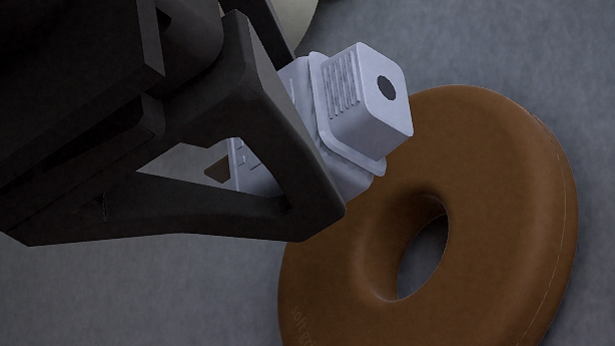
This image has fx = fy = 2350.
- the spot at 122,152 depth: 47.2 cm.
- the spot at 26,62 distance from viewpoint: 46.0 cm.
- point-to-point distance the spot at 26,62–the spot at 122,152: 2.8 cm.
